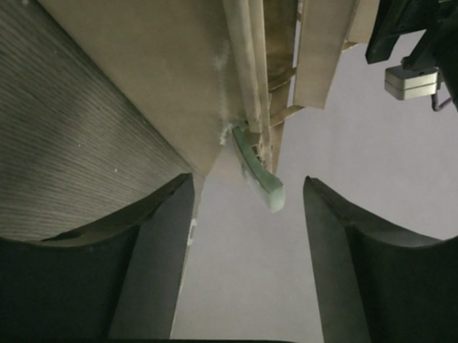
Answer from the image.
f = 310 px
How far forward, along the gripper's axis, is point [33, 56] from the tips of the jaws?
Estimated 0.048 metres.
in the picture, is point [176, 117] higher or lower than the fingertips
Point [176, 117] is higher in the picture.
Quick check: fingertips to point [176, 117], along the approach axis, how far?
About 0.089 metres along the axis.
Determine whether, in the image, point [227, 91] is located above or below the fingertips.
In the image, point [227, 91] is above the fingertips.
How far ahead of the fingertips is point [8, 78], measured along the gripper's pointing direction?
0.031 metres forward.
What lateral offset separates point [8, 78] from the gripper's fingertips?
My estimate is 0.108 metres left.
